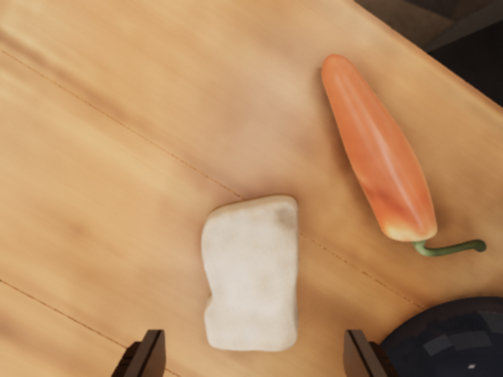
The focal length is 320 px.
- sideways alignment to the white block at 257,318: Right 3 mm
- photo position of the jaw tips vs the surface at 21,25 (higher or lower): Lower
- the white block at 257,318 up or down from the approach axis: Down
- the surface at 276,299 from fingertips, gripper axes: Right 16 mm, then down 13 mm, then forward 61 mm
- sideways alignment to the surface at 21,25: Left 153 mm
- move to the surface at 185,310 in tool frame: Left 53 mm, then down 36 mm, then forward 86 mm
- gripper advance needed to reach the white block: 62 mm
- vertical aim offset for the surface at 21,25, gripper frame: Up 170 mm
